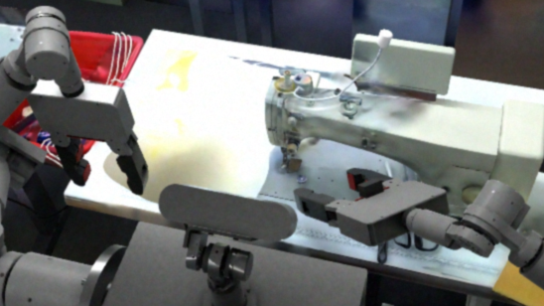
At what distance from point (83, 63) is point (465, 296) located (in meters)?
1.300

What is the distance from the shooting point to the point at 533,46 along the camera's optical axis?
249.4 cm

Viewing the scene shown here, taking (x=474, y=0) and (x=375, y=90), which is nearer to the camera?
(x=375, y=90)

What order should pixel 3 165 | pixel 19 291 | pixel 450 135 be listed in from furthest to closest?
pixel 450 135, pixel 3 165, pixel 19 291

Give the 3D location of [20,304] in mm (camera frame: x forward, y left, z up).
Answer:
(1054, 349, -210)

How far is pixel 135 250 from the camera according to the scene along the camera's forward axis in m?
1.013

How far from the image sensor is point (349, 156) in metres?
1.694

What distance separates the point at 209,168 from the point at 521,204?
73.5 cm

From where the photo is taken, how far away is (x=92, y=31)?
10.095 feet

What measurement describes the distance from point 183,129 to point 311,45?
130.9 cm

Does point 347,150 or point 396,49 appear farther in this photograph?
point 347,150

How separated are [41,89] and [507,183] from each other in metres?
0.890

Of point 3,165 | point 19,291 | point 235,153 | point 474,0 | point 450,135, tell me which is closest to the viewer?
point 19,291

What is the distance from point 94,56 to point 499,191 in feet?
3.999

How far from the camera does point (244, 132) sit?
173.7 centimetres

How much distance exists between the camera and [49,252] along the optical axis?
95.90 inches

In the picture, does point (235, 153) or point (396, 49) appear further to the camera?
point (235, 153)

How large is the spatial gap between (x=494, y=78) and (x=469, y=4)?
13.72 inches

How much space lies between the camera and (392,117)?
4.776 ft

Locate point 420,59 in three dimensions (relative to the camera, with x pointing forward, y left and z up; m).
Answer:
(1.422, -0.278, 0.176)

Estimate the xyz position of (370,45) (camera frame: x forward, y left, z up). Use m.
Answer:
(1.435, -0.187, 0.204)

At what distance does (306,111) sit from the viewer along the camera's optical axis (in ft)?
4.858

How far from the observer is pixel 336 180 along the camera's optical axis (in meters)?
1.658
